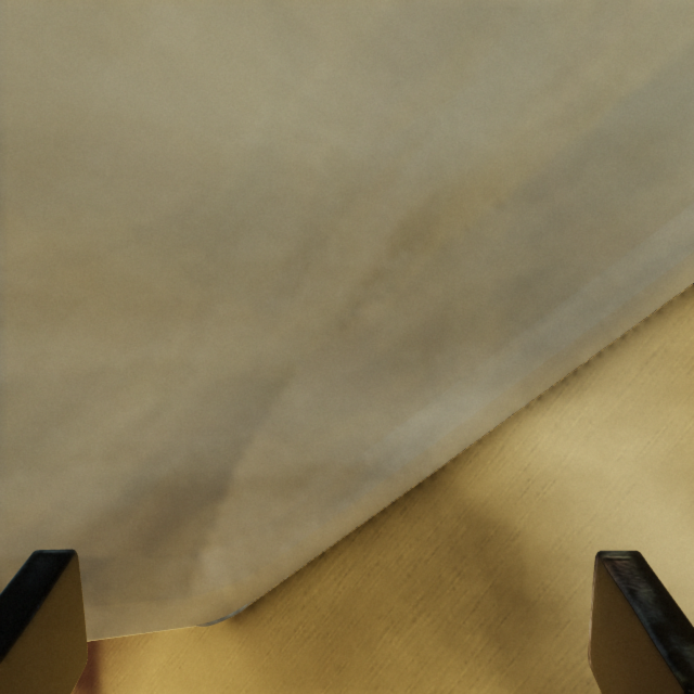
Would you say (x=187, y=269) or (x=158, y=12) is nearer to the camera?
(x=158, y=12)

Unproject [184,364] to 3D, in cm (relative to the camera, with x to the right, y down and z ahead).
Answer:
(-3.2, 0.4, 16.2)

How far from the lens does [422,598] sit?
0.864 feet

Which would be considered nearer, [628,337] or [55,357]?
[55,357]

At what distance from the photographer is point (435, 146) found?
0.145 meters

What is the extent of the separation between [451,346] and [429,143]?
0.251 feet

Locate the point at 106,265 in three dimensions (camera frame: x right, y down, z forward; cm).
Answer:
(-3.8, -1.3, 12.8)

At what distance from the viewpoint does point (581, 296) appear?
219mm

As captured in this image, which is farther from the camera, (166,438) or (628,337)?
(628,337)

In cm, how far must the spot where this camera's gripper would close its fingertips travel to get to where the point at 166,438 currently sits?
5.3

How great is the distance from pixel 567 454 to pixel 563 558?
31 mm

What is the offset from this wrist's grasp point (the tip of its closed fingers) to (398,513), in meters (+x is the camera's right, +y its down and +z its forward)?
(0.019, 0.016, 0.125)

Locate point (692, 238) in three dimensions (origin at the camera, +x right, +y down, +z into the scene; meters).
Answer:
(0.092, -0.029, 0.218)

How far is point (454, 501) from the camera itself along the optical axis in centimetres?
26.6

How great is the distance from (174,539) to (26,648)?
11.1 cm

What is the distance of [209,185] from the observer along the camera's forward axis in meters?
0.125

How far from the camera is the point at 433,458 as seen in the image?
0.841 ft

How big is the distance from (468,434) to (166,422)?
110 mm

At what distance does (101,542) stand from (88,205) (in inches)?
4.44

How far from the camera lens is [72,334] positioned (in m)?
0.138

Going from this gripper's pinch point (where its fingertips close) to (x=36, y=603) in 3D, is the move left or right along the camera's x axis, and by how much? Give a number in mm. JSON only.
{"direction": "left", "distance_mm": 43}

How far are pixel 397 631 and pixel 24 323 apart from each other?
0.589 feet

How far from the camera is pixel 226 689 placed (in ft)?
0.958

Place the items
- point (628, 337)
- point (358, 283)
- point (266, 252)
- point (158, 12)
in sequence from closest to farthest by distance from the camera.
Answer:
point (158, 12) < point (266, 252) < point (358, 283) < point (628, 337)

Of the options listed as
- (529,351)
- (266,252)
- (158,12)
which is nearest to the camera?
(158,12)

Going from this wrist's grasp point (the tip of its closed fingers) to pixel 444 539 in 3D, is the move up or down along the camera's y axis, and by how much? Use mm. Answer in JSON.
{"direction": "down", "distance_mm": 23}

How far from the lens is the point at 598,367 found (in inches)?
9.95
